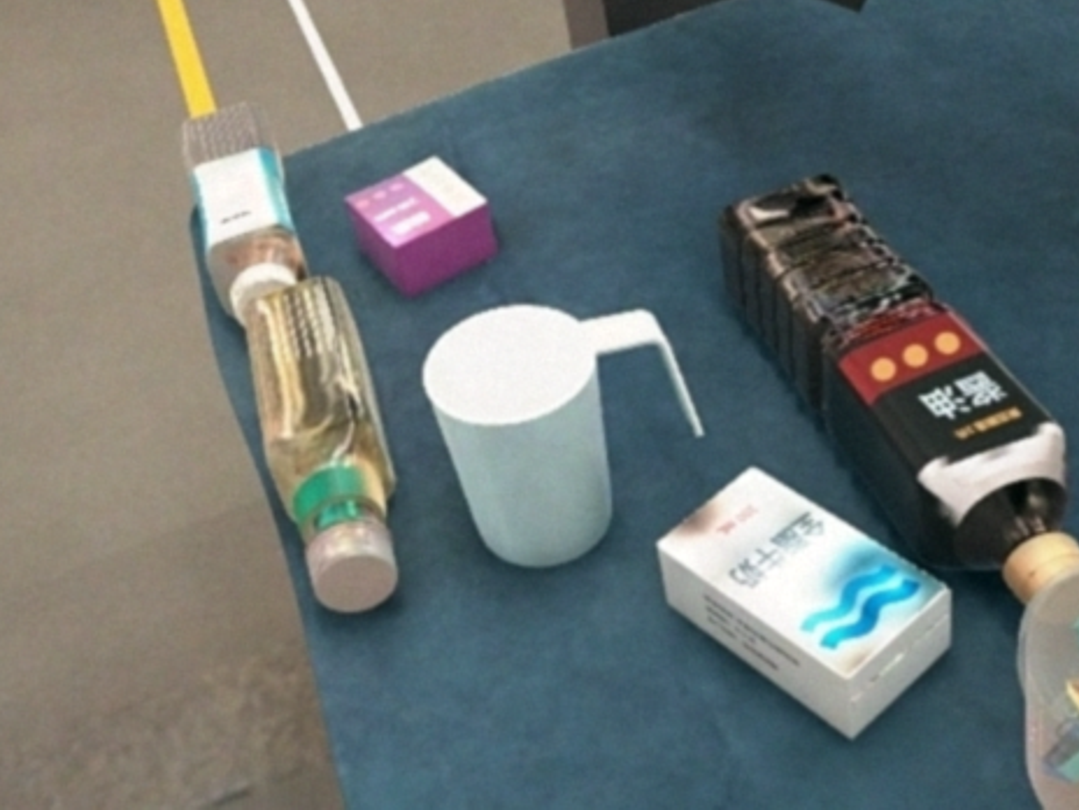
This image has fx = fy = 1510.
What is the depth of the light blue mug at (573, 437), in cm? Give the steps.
True span ≈ 11.4 cm
Opposite edges: (523, 305), (607, 525)
Span in pixels = √((607 − 523)² + (525 − 305)²) = 235 px
Depth = focal length × true span ÷ span in pixels = 1510 × 11.4 ÷ 235 = 73.3 cm
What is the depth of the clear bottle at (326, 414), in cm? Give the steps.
True span ≈ 6.2 cm
Opposite edges: (263, 430), (376, 402)
Span in pixels = √((376 − 263)² + (430 − 402)²) = 116 px
Depth = focal length × true span ÷ span in pixels = 1510 × 6.2 ÷ 116 = 80.7 cm
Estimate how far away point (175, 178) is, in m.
2.50
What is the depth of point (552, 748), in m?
0.64
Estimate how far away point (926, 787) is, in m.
0.58
